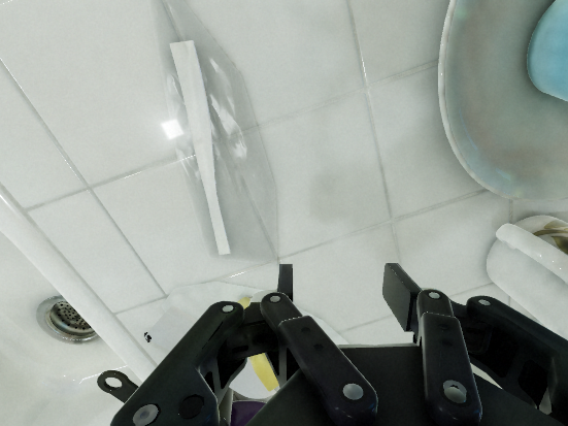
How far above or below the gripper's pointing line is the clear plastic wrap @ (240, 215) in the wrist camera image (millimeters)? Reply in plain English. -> 18 millimetres up in the wrist view.
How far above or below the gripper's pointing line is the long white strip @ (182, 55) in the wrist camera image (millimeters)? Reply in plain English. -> 127 millimetres up in the wrist view.
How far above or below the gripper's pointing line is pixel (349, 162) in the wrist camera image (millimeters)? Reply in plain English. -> 60 millimetres up in the wrist view.
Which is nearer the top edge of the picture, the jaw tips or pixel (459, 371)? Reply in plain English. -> The jaw tips are closer to the top edge than pixel (459, 371).
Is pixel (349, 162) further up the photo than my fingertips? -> Yes.
